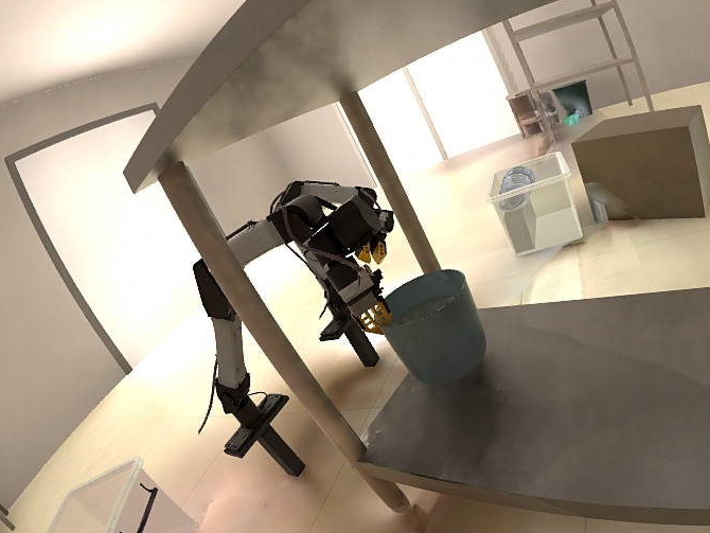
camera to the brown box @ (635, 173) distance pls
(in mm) 1199 mm
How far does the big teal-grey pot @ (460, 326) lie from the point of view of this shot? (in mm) 650 mm
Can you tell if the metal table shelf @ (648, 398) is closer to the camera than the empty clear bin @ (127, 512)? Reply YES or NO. YES
